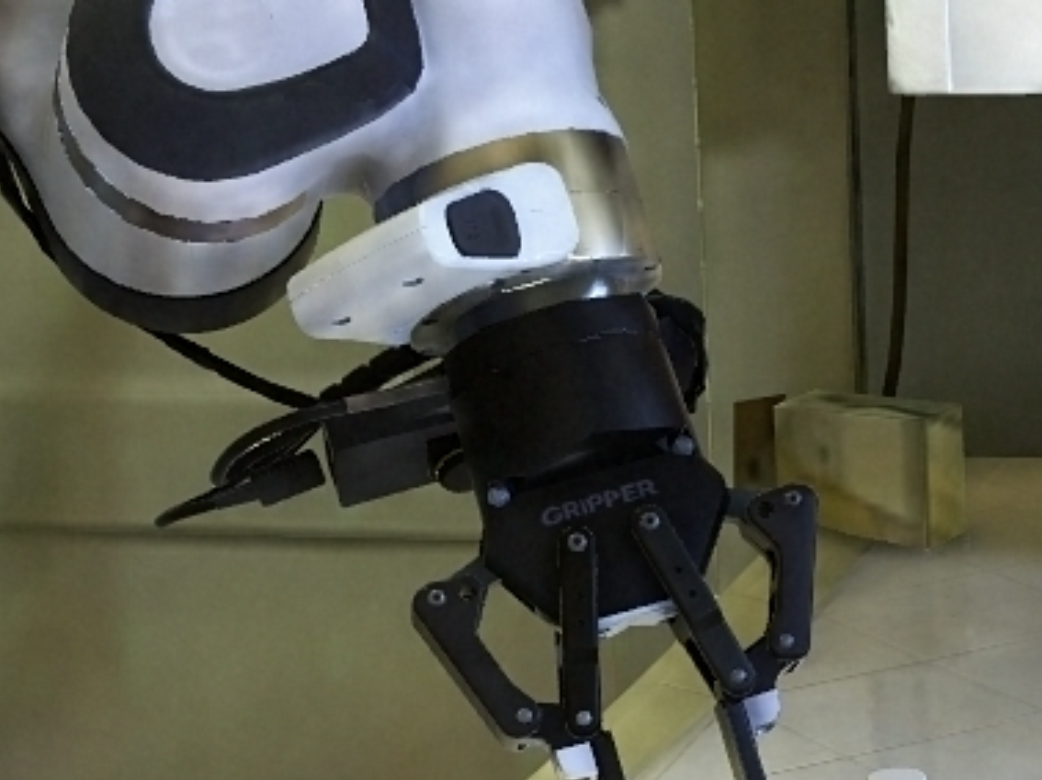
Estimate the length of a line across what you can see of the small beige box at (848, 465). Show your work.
Physical size: about 7.7 cm
Endpoints: (842, 531), (856, 394)
Apparent size = sqrt((856 - 842)^2 + (531 - 394)^2) = 138 px
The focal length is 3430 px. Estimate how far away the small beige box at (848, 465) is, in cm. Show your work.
Distance from the camera = focal length * physical size / apparent size = 3430 * 7.7 / 138 = 191.4 cm
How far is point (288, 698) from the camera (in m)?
2.44
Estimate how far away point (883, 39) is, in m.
2.03
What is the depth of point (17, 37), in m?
1.19
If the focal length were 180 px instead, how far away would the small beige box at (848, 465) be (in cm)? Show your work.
Distance from the camera = focal length * physical size / apparent size = 180 * 7.7 / 138 = 10.0 cm
